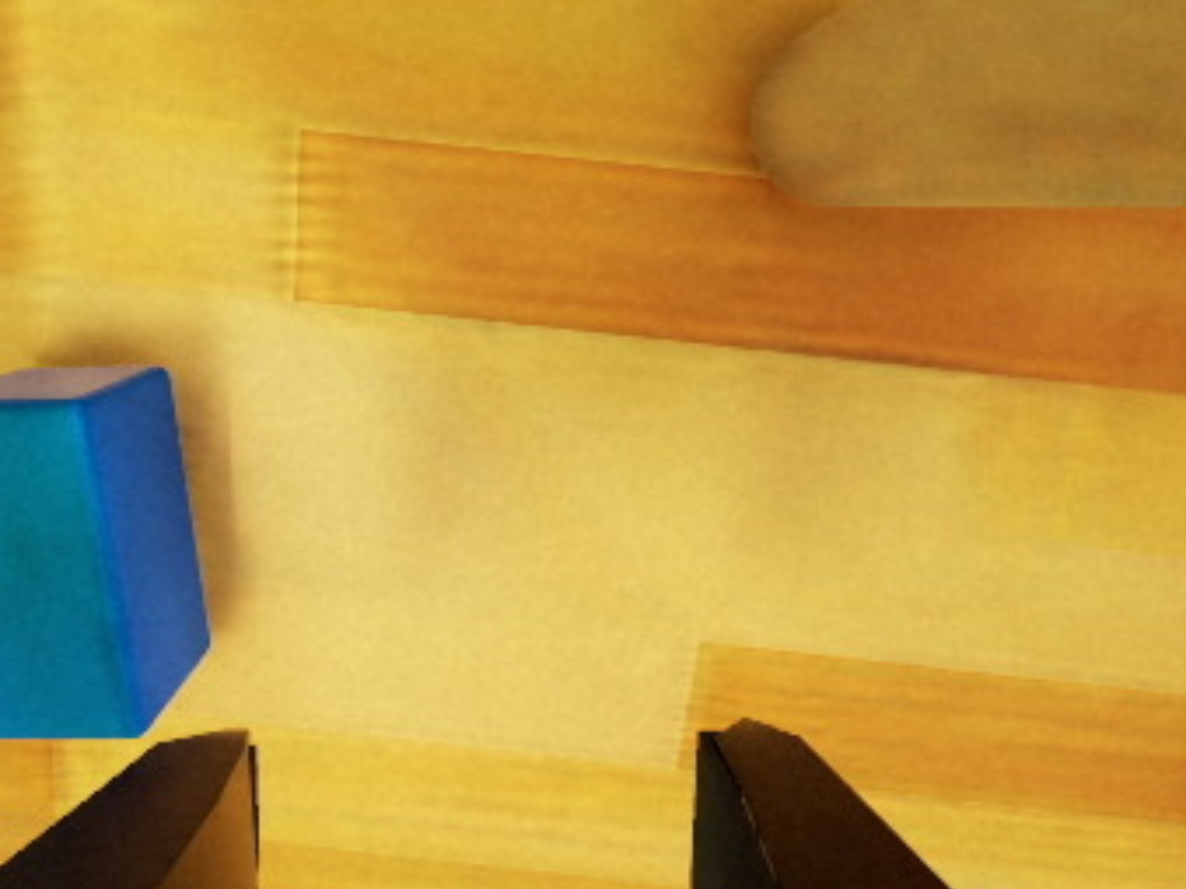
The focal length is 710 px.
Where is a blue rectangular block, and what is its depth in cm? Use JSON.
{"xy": [82, 509], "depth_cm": 10.8}
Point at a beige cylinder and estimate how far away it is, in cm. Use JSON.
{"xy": [991, 71], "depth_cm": 5.7}
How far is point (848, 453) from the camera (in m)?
0.132
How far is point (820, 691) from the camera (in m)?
0.144
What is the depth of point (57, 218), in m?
0.126
